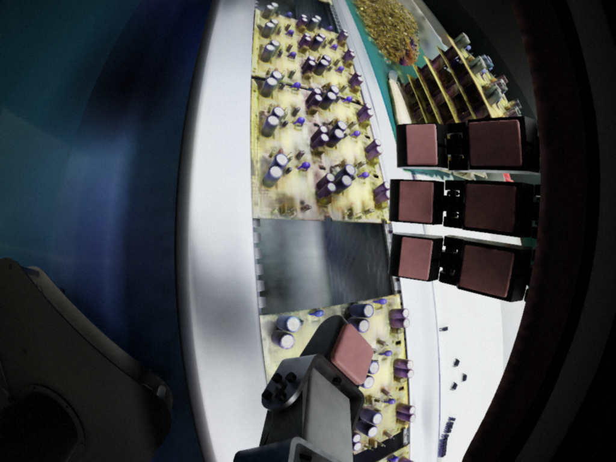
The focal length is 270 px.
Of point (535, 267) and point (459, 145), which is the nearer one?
point (535, 267)

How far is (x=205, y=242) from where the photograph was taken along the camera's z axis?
186mm

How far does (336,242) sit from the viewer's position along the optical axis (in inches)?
14.21

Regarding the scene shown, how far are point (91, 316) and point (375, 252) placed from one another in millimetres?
989

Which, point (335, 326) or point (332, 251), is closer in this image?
point (335, 326)

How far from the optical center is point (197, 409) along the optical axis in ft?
0.490

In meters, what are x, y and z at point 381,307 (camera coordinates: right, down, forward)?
(0.069, 0.072, 0.241)

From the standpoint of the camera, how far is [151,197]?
0.915 meters

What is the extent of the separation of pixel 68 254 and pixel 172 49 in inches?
45.48

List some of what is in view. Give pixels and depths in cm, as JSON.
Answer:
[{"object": "cream flat brush", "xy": [402, 113], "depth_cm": 32.2}, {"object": "green mat", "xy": [373, 52], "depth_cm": 36.1}, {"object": "yellow circuit board", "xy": [334, 148], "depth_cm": 26.5}]

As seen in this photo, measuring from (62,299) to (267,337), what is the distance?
71.9 cm

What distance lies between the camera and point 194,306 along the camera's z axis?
0.559ft

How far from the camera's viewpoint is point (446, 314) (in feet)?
0.905

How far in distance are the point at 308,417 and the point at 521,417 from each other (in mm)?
75

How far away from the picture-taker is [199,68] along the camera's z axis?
0.714ft

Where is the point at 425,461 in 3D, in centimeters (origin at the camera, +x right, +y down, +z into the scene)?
(14.2, 27.8, 21.6)

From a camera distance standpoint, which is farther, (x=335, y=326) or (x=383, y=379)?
(x=383, y=379)

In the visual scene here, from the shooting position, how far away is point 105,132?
0.869 meters
